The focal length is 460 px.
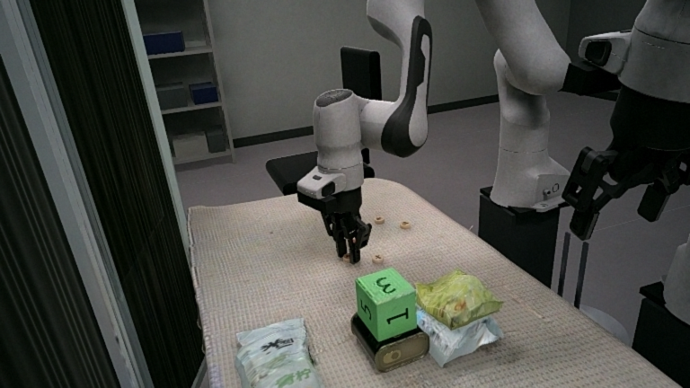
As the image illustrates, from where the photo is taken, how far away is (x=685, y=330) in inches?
28.36

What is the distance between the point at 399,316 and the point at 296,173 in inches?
59.45

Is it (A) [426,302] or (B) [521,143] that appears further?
(B) [521,143]

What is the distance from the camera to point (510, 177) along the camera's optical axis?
1116 millimetres

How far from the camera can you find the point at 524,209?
1105 millimetres

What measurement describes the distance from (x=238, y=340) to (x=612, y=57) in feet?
2.074

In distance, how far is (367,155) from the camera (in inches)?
89.95

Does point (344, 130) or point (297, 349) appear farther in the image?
point (344, 130)

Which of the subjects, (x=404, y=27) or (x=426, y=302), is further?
(x=404, y=27)

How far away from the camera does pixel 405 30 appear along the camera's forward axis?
83.5cm

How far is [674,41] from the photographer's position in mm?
358

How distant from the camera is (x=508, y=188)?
1127 mm

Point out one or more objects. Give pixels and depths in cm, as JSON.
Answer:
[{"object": "black luncheon meat tin", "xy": [382, 354], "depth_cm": 66.3}, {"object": "green cube", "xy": [384, 311], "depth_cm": 64.8}, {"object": "yellow green snack bag", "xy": [469, 300], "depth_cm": 69.8}, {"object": "white snack bag", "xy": [483, 334], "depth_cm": 70.0}]

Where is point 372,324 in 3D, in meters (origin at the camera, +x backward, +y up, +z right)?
(-0.670, -0.191, 0.040)

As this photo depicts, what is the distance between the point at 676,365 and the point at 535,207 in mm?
441

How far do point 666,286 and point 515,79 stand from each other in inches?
19.67

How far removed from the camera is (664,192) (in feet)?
1.586

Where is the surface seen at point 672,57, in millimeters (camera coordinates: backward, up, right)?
(-362, 108, 259)
